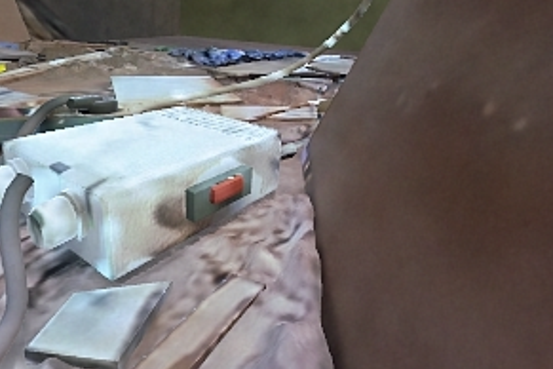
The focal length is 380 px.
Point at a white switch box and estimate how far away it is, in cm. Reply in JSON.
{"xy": [179, 181], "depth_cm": 22.7}
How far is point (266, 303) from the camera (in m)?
0.194
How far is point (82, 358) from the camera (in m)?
0.155
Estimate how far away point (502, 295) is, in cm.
9.9
